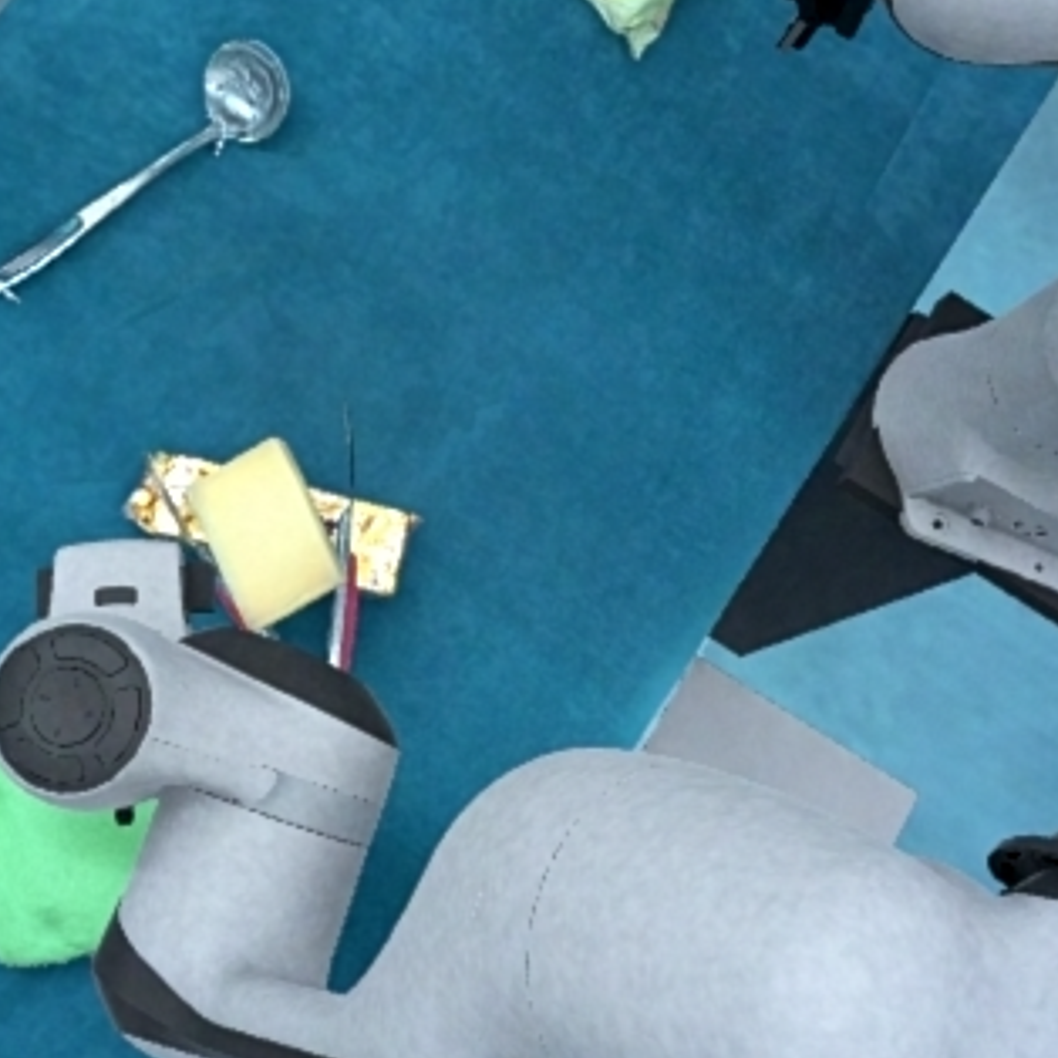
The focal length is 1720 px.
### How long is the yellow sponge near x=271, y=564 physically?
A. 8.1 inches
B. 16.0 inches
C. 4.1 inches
C. 4.1 inches

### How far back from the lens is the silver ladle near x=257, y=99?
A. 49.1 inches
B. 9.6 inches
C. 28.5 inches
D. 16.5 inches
A. 49.1 inches

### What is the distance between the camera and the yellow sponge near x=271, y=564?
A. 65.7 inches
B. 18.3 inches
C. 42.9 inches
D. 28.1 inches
C. 42.9 inches

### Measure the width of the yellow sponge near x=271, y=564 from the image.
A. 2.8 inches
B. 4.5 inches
A. 2.8 inches

